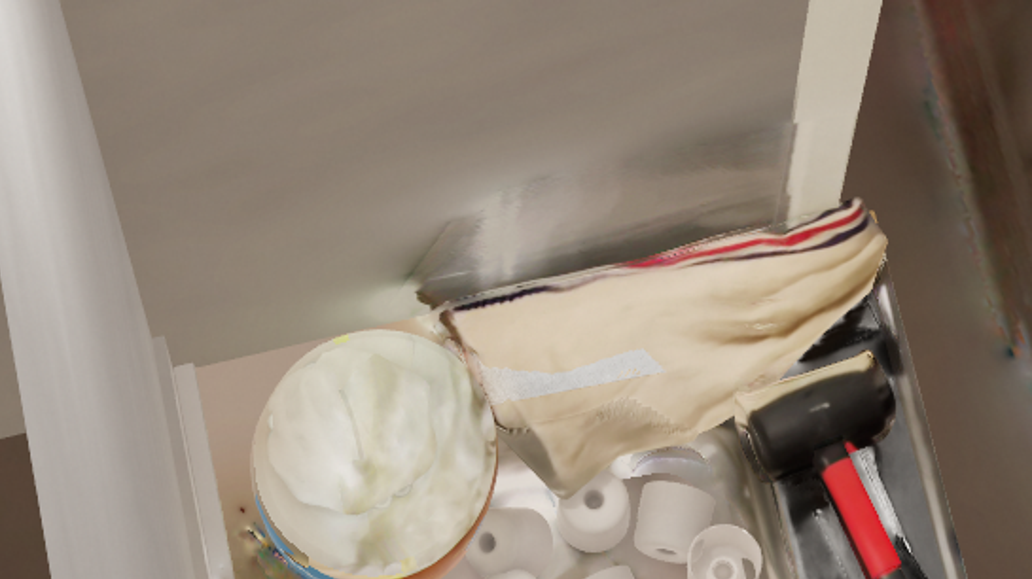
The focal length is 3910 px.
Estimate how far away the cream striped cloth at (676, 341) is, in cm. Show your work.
True size ~ 14.7 cm
Opposite edges: (654, 259), (701, 433)
Apparent size = sqrt((701 - 654)**2 + (433 - 259)**2) = 180 px
Distance from the camera = focal length * true size / apparent size = 3910 * 14.7 / 180 = 319.3 cm
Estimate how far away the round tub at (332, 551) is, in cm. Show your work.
True size ~ 19.3 cm
Opposite edges: (265, 408), (484, 518)
Apparent size = sqrt((484 - 265)**2 + (518 - 408)**2) = 245 px
Distance from the camera = focal length * true size / apparent size = 3910 * 19.3 / 245 = 308.0 cm
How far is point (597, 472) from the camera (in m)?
3.197
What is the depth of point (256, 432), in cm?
307.4
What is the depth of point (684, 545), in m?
3.211
